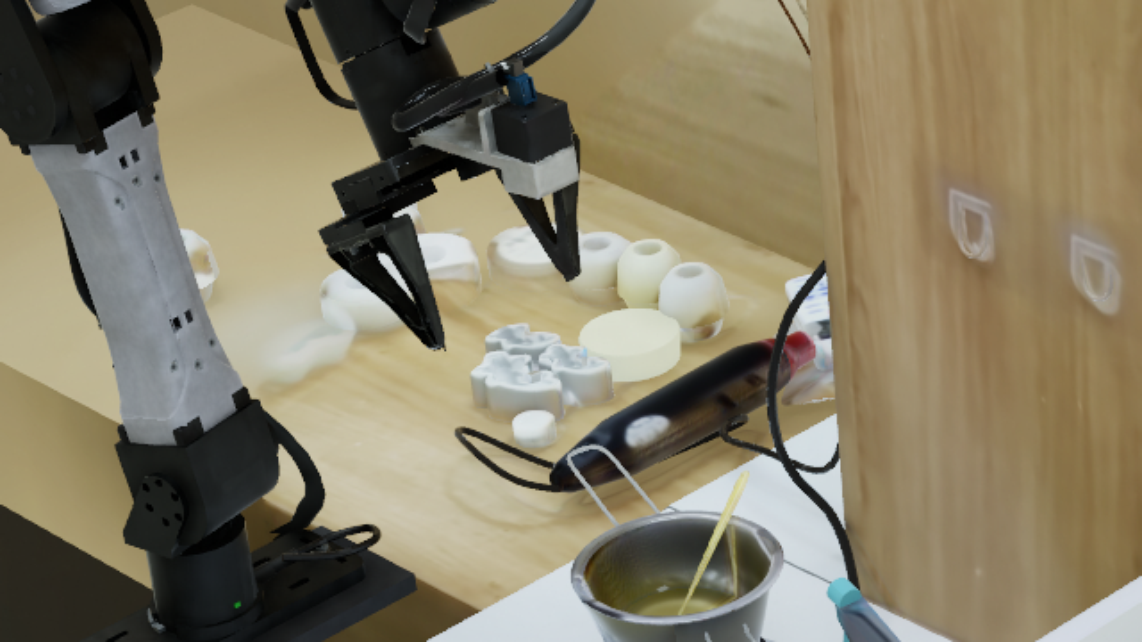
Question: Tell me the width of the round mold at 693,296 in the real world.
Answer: 0.05 meters

